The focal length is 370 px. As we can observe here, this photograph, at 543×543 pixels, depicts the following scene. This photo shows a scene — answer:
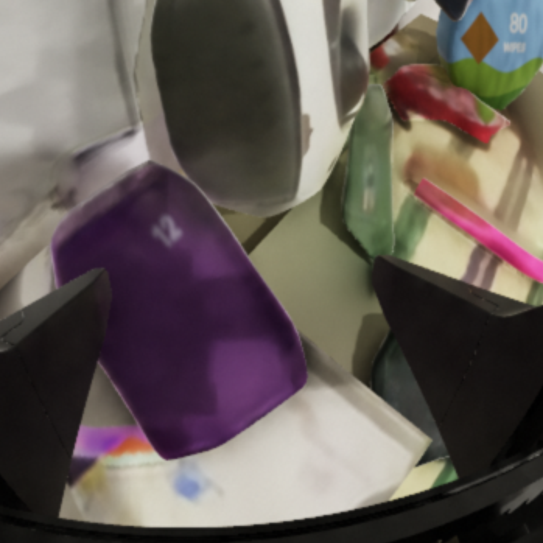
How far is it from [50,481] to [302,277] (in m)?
0.248

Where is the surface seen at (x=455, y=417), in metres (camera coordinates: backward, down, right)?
(-0.081, 0.037, 0.047)

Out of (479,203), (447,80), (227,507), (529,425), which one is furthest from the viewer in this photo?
(447,80)

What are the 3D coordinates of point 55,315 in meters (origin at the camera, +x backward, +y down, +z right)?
(-0.069, 0.010, -0.046)

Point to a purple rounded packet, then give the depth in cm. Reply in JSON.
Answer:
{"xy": [189, 392], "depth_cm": 14.2}

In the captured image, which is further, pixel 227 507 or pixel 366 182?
pixel 366 182

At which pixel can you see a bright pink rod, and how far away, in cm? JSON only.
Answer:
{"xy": [493, 240], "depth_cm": 28.6}

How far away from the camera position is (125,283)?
139 mm

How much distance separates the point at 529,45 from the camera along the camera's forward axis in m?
0.265

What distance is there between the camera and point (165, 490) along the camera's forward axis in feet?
0.454

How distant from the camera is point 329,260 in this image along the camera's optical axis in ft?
0.986

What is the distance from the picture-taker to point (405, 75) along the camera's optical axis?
14.55 inches

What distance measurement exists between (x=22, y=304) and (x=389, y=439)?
200 mm

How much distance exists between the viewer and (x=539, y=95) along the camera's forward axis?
15.94 inches

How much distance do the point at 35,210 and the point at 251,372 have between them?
0.155m

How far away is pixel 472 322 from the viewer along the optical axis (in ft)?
0.245

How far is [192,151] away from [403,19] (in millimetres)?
540

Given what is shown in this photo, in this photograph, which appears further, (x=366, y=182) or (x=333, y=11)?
(x=366, y=182)

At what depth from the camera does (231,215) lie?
0.340m

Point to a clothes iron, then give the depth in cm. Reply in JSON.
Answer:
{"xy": [248, 66], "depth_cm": 15.4}
